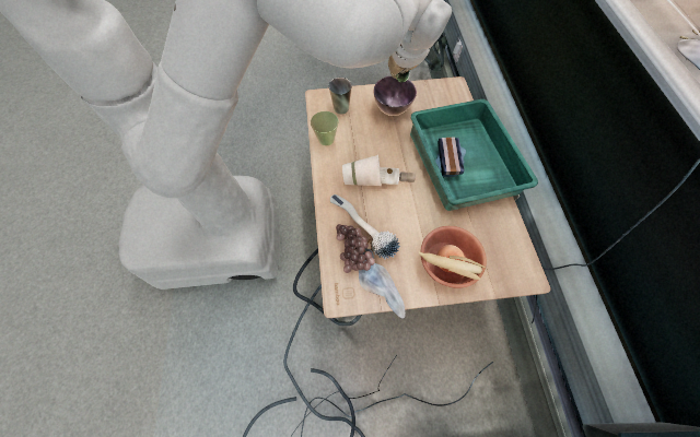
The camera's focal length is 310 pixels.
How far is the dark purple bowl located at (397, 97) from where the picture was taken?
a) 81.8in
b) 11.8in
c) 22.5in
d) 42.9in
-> d
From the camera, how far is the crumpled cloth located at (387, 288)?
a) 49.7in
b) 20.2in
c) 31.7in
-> c
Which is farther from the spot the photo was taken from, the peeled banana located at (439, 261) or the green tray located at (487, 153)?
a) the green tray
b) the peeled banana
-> a
